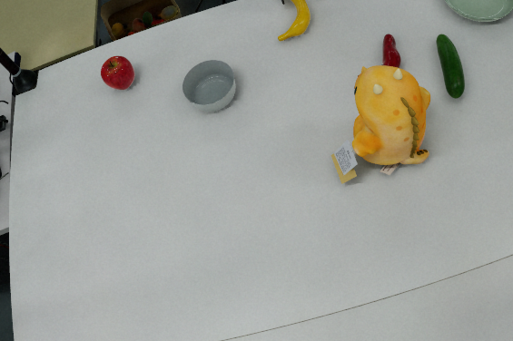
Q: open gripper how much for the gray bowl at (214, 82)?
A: About 11.8 cm
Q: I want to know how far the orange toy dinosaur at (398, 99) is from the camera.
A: About 72.6 cm
